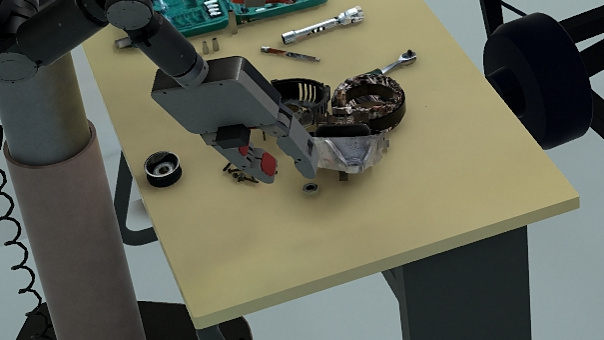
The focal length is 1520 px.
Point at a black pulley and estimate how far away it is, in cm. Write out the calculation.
Pixel: (159, 179)
Edges: (146, 173), (179, 164)
Span in pixels = sqrt((179 - 146)**2 + (173 - 164)**2) = 34 px
Actual span ~ 5.6 cm
Depth = focal length * actual span / span in pixels = 1520 * 5.6 / 34 = 250.4 cm
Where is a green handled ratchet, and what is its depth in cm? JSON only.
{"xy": [405, 57], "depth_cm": 277.4}
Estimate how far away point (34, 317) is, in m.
3.090
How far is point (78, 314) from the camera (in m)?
2.685
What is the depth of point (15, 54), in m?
2.014
